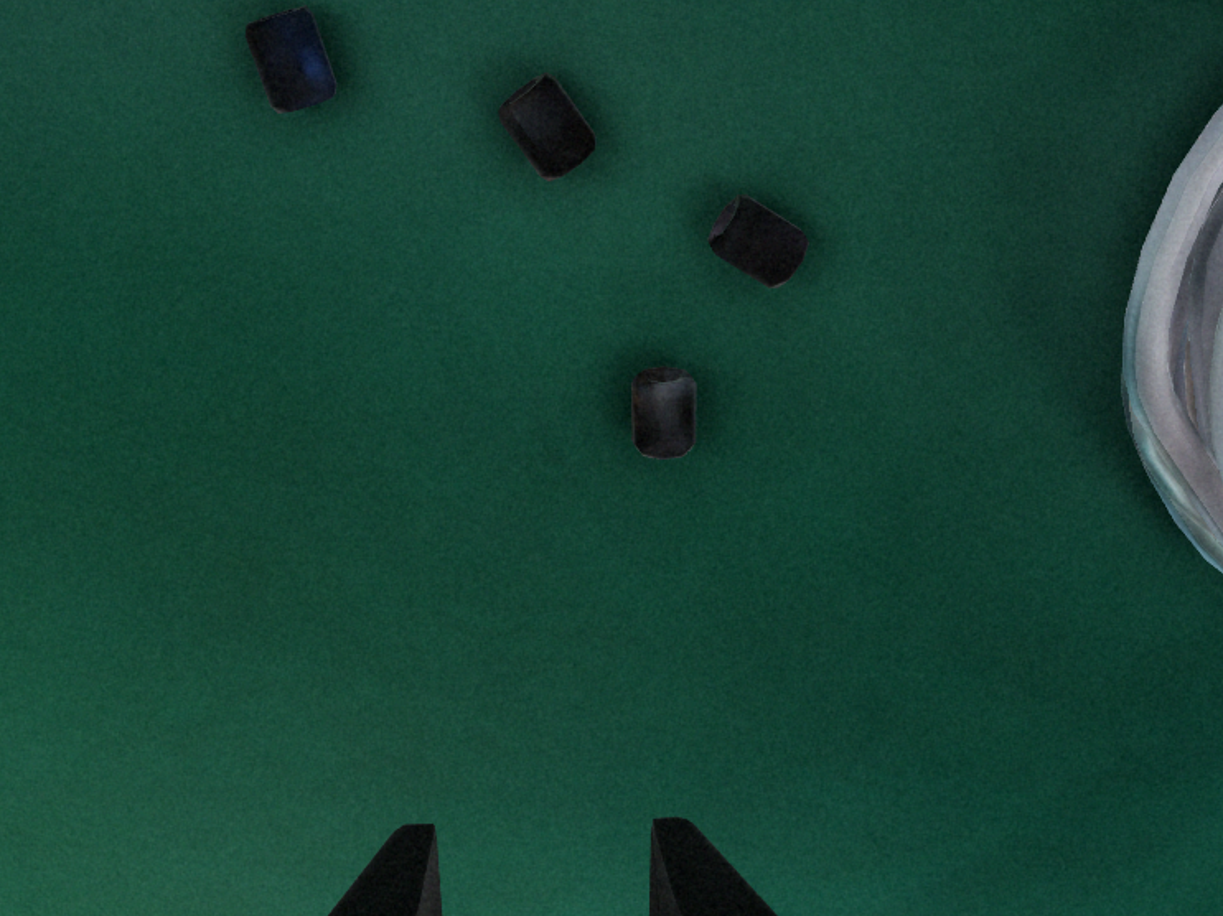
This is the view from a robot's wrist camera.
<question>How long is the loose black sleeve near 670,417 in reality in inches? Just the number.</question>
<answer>0.4</answer>
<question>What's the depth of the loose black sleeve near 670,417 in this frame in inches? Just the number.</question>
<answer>6.1</answer>
